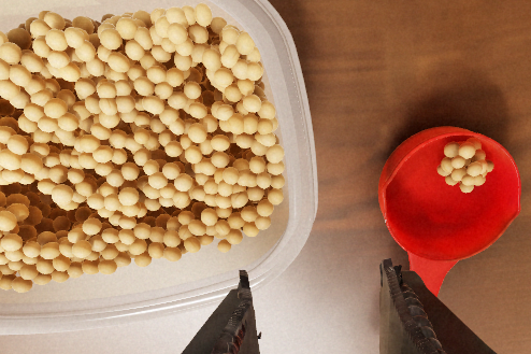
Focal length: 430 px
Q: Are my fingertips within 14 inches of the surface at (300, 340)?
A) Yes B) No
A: A
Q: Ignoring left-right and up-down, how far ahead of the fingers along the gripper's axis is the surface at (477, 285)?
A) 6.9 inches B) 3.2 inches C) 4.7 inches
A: C
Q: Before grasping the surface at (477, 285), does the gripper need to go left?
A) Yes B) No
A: B
